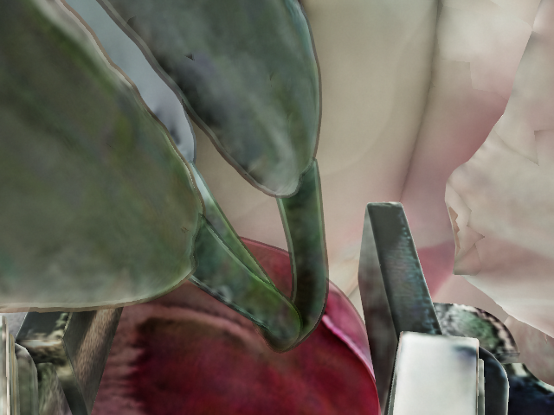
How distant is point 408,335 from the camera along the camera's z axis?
0.244ft

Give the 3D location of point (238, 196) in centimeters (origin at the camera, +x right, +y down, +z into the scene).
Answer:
(-1.1, -0.3, 16.5)

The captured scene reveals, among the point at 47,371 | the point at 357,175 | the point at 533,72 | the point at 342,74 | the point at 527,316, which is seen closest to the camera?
the point at 533,72

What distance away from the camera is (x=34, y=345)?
8.6 centimetres

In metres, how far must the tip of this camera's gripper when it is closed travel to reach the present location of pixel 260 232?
0.05

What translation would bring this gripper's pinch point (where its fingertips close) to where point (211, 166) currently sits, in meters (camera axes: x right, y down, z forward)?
(-0.010, -0.016, 0.030)

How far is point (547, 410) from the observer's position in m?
0.08

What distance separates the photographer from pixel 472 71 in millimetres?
165

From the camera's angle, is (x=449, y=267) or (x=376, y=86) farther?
(x=449, y=267)

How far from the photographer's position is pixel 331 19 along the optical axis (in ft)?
0.49

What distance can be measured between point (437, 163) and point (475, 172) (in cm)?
11.8

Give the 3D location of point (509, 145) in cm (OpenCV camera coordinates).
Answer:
(2.6, -0.7, 6.4)

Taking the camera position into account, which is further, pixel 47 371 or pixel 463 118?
pixel 463 118

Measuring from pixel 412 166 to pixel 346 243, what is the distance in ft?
0.11

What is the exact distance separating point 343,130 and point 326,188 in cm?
2.0

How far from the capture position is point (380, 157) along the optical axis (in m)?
0.19

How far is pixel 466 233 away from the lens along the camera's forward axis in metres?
0.08

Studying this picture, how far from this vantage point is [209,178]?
0.16 meters

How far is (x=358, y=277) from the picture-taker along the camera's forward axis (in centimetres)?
12.4

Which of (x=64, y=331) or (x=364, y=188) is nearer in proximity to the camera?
(x=64, y=331)

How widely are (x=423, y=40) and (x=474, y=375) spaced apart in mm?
124

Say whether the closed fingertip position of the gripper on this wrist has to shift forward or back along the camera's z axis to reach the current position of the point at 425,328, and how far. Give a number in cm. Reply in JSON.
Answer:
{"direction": "back", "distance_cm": 3.7}

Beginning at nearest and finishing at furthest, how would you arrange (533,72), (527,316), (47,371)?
(533,72)
(47,371)
(527,316)

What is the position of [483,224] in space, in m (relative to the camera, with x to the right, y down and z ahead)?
(0.028, 0.002, 0.079)

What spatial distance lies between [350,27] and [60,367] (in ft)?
0.36

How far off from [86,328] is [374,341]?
0.05 metres

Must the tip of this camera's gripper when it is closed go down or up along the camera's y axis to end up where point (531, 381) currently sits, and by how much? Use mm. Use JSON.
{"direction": "down", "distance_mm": 20}
